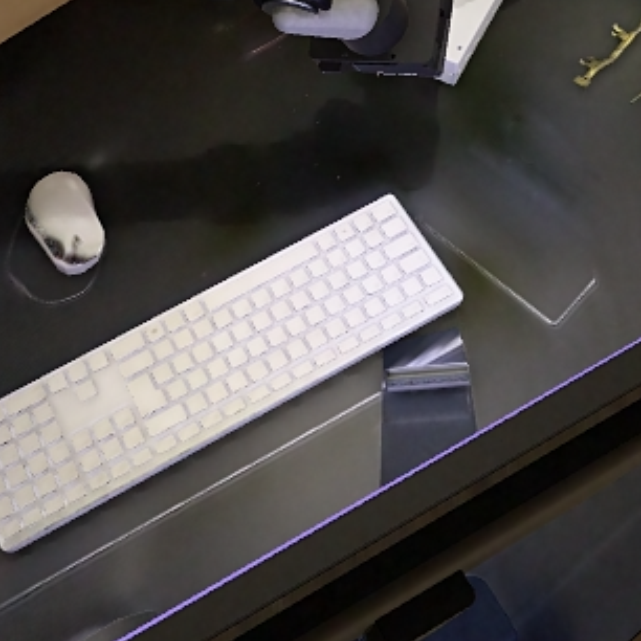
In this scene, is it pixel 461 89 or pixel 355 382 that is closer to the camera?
pixel 355 382

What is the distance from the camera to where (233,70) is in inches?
37.69

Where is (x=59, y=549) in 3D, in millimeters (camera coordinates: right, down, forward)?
(-211, 185, 796)

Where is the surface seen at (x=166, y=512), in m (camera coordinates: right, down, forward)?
(-0.126, 0.156, 0.805)

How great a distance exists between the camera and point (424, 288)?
84.7 cm

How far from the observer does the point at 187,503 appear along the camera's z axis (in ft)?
2.65

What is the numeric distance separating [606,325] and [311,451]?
27.8 centimetres

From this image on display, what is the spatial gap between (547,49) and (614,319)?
0.943 feet

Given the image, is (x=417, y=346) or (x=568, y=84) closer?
(x=417, y=346)

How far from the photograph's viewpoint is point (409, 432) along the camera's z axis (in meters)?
0.82

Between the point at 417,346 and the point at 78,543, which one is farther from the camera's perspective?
the point at 417,346

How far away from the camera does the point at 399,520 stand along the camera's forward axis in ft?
1.30

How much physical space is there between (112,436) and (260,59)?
0.41 metres

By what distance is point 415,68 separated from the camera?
76.2 cm

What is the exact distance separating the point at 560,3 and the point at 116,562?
68.3cm

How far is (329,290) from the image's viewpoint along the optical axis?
2.793 ft

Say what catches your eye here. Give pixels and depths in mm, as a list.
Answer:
- white computer mouse [78, 248]: 863 mm
- white keyboard [179, 403]: 813 mm

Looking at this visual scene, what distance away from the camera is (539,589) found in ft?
2.56
